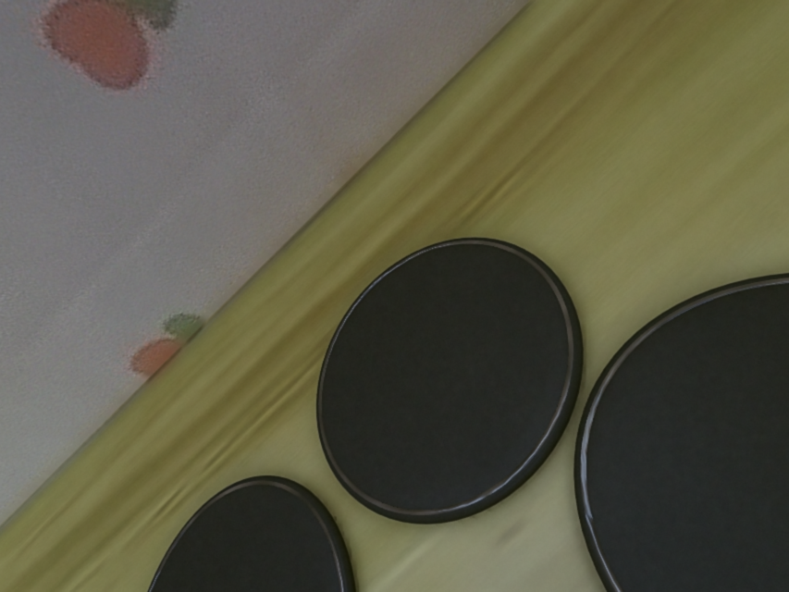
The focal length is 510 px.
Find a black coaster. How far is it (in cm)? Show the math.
Pixel: (405, 437)
Edges: (358, 502), (540, 260)
Apparent size = sqrt((540 - 358)^2 + (502 - 260)^2) = 303 px
True size: about 10.8 cm
Depth = focal length * true size / apparent size = 510 * 10.8 / 303 = 18.2 cm
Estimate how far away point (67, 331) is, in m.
0.27
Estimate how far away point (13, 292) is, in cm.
23.9
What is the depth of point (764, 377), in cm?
13.1
